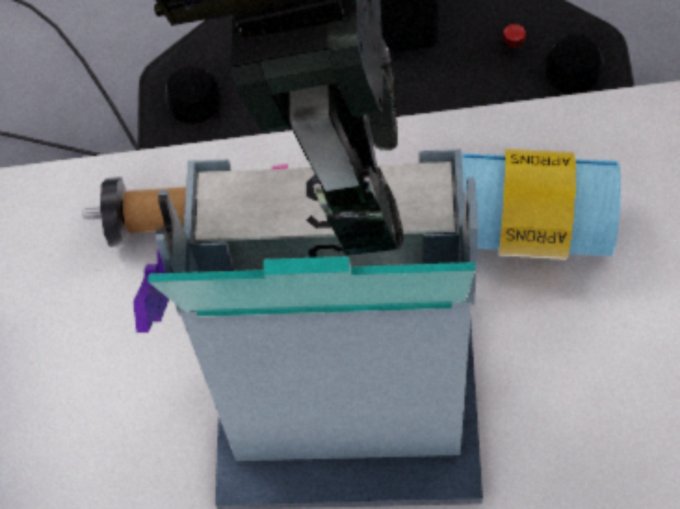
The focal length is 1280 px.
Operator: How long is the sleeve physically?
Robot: 7.5 cm
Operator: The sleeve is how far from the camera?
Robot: 87.3 cm
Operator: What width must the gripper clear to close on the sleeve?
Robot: 4.7 cm
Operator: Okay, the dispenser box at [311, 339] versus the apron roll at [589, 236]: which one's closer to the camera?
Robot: the dispenser box
